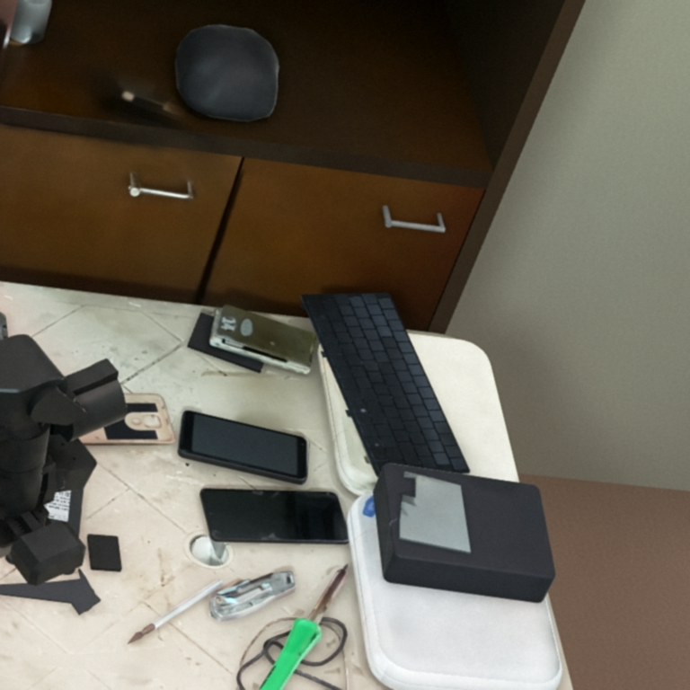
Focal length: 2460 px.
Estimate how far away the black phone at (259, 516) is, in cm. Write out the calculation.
Actual span ≈ 16.3 cm
Endpoints: (205, 515), (344, 518)
Span in the image = sqrt((344 - 205)^2 + (518 - 515)^2) = 139 px
Depth = focal length * actual span / span in the image = 2460 * 16.3 / 139 = 288.5 cm
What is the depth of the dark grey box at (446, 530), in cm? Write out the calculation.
Actual span ≈ 19.3 cm
Endpoints: (376, 521), (550, 545)
Span in the image = sqrt((550 - 376)^2 + (545 - 521)^2) = 176 px
Depth = focal length * actual span / span in the image = 2460 * 19.3 / 176 = 269.8 cm
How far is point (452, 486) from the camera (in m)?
2.725
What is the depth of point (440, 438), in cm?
284.3
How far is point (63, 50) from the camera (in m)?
2.962
